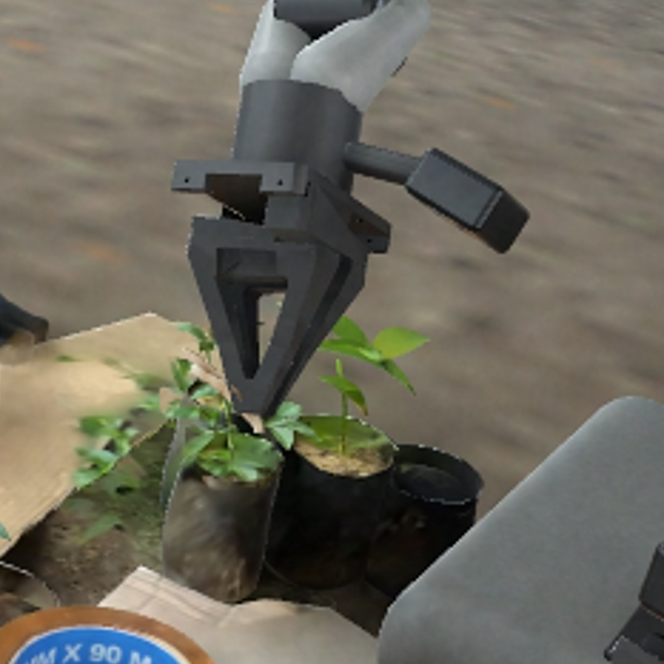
Question: what is distance of pixel x=440, y=577 to the camera
Measure in centimeters.
Answer: Roughly 104.3 cm

Question: the camera and the plant bag at x=212, y=562 more than 50 cm apart? Write 1 for yes and 0 for no.
Answer: 1

Question: Distance, the plant bag at x=212, y=562 to pixel x=440, y=577 (centimeters)?
Answer: Roughly 30.7 cm

Question: distance from camera to pixel x=215, y=249 (centimeters)?
Answer: Roughly 72.3 cm

Question: How far does the camera sit from pixel x=383, y=229 (centimeters)?
Answer: Roughly 76.3 cm

